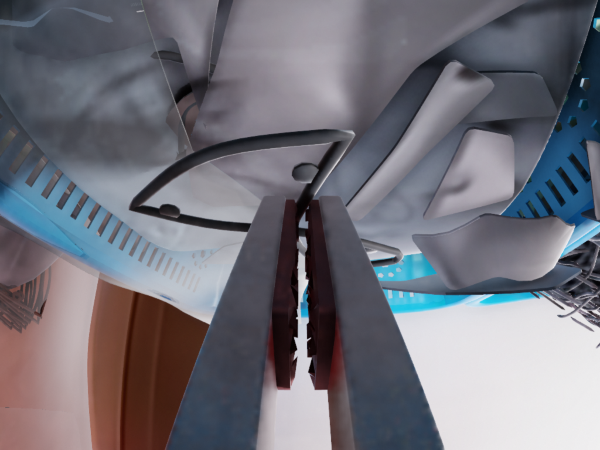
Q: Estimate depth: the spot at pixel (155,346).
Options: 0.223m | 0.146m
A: 0.223m
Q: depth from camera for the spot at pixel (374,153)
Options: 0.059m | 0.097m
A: 0.097m
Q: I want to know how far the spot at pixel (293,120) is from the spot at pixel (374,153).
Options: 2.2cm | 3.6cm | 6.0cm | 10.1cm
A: 3.6cm
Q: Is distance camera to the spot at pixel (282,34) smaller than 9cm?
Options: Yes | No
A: Yes
